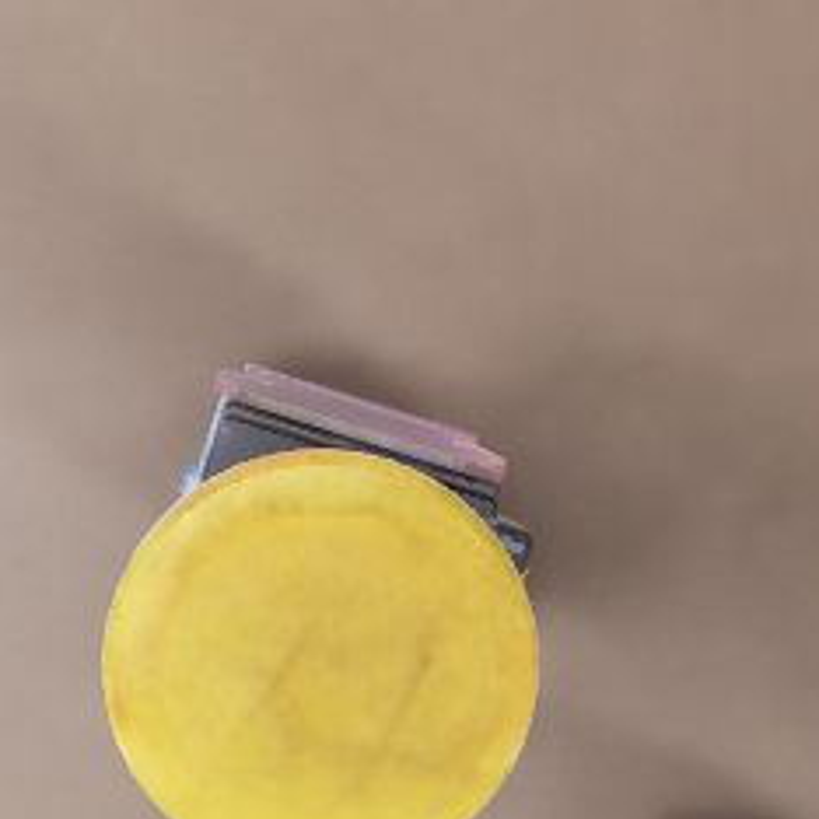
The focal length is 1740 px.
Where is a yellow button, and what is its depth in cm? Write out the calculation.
Location: (306, 610)
Opposite edges: (122, 574), (534, 704)
Size in the image = √((534 - 122)² + (704 - 574)²) = 432 px
Actual size ≈ 3.8 cm
Depth = focal length · actual size / size in the image = 1740 · 3.8 / 432 = 15.3 cm
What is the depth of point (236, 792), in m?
0.151
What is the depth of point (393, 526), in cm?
14.9
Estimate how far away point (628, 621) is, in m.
0.231
